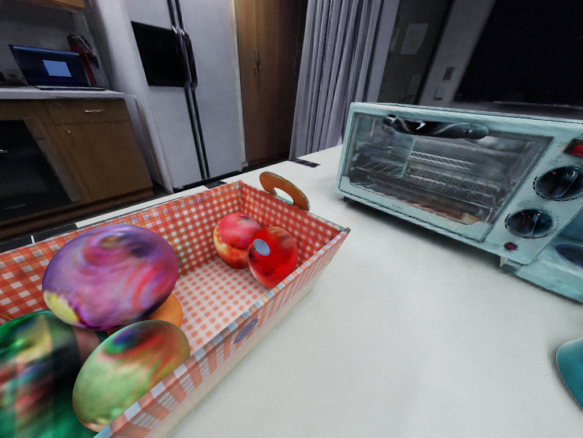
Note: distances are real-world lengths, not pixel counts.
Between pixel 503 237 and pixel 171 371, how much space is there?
1.336 ft

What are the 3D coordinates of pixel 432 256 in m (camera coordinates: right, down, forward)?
(0.230, 0.062, 0.336)

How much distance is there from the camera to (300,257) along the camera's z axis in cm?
25.7

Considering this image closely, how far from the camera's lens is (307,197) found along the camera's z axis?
493 mm

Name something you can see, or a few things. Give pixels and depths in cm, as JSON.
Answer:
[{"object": "light blue toaster oven", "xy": [514, 174], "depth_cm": 26.0}, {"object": "purple toy", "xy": [88, 293], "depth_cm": 11.9}, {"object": "red apple", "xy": [276, 247], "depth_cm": 21.4}]

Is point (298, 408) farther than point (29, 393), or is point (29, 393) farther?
point (298, 408)

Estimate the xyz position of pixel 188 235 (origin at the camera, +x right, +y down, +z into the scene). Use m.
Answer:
(-0.131, 0.021, 0.262)

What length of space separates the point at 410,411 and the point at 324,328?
9.1 centimetres

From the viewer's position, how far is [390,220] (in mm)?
424

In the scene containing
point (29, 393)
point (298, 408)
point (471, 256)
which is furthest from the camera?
point (471, 256)

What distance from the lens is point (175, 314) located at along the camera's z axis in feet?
0.610

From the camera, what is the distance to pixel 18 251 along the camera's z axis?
0.535 ft

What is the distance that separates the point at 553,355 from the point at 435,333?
115 millimetres

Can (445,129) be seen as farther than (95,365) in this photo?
Yes

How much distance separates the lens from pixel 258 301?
0.133m

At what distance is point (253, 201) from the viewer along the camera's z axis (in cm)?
29.1

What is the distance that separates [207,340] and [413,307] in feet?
0.784

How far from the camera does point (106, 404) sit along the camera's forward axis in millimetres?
94
